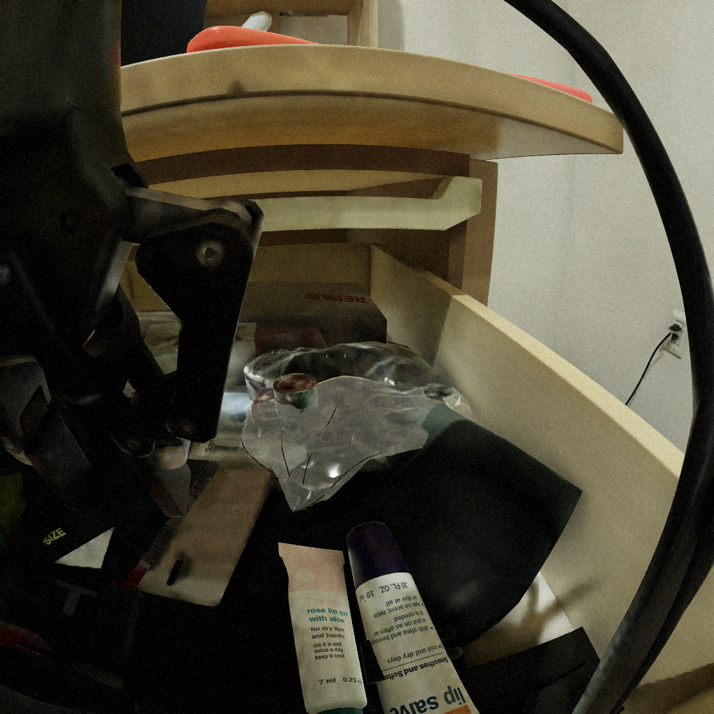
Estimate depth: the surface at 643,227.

0.751 m, roughly.

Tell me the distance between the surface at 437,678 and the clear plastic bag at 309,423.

0.123 m or so.

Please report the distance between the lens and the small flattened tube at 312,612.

I'd estimate 0.084 m.

